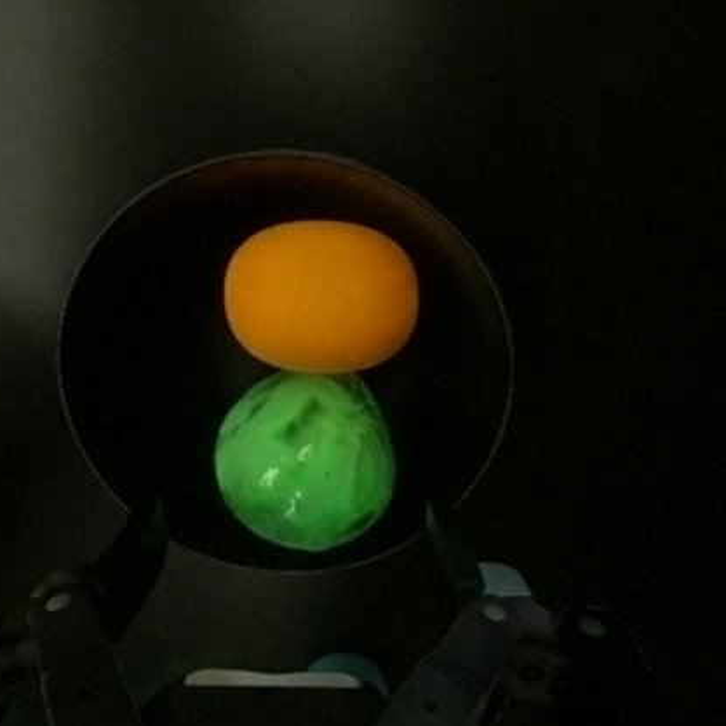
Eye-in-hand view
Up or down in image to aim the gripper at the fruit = up
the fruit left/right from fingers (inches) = 0.5 to the right
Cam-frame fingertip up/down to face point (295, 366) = up
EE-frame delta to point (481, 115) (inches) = 3.0 to the right, 5.4 up and 3.4 forward
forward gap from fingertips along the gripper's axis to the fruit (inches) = 0.4
